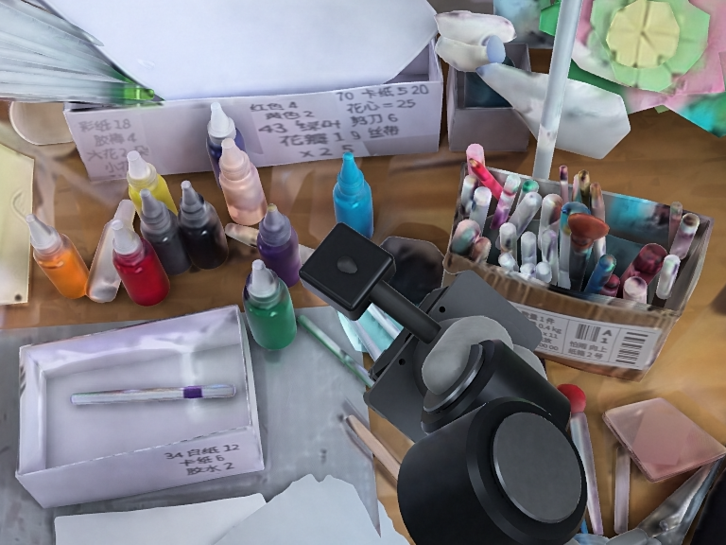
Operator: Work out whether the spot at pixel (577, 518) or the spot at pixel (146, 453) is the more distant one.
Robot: That would be the spot at pixel (146, 453).
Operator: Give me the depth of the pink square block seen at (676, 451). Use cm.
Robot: That's 70 centimetres.
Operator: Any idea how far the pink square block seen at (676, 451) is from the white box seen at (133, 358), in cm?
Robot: Roughly 42 centimetres.
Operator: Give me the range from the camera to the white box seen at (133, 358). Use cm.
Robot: The white box seen at (133, 358) sits about 75 centimetres away.
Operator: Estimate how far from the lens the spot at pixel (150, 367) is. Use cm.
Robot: Looks like 76 centimetres.
